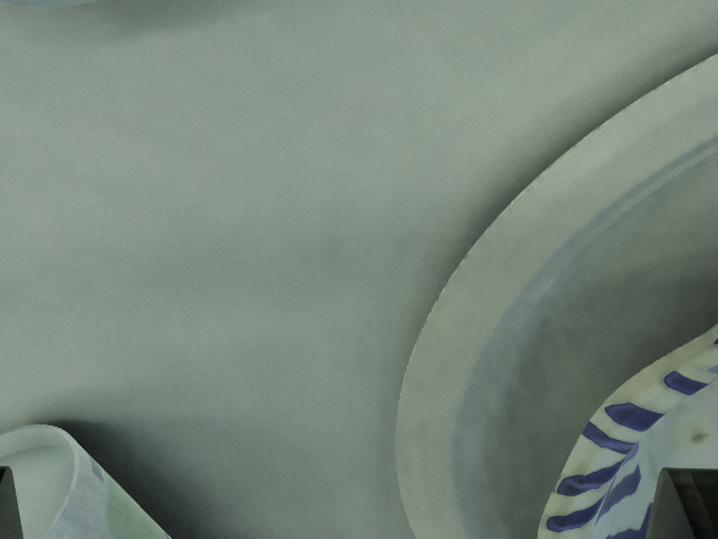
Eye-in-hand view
deeper of the spot at (515, 477) and the spot at (549, 89) = The spot at (515, 477)
the spot at (457, 56) z-depth = 19.7 cm
the spot at (457, 56) → the spot at (143, 501) length = 15.4 cm
the spot at (450, 479) camera range = 23.9 cm
far object the spot at (65, 212) vs the spot at (143, 501) = The spot at (143, 501)
the spot at (123, 298) depth = 23.9 cm
